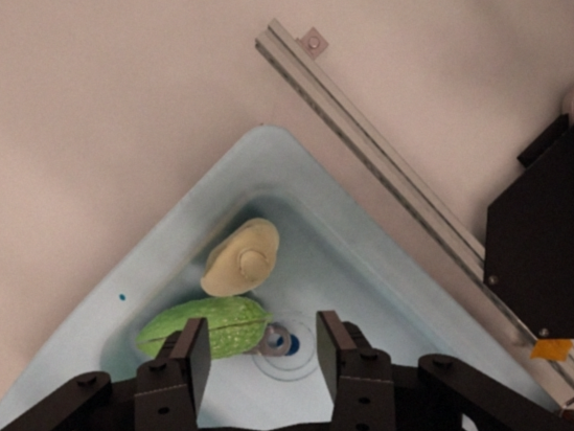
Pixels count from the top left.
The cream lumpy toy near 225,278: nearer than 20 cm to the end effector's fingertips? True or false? True
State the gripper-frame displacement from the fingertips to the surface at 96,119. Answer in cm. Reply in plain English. I can touch the surface at 96,119 with my fingertips by moving 13.0 cm left, 10.4 cm up and 18.7 cm forward.
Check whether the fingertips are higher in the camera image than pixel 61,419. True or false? True.
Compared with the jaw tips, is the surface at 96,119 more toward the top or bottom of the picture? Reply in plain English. The surface at 96,119 is nearer the top of the picture than the jaw tips.
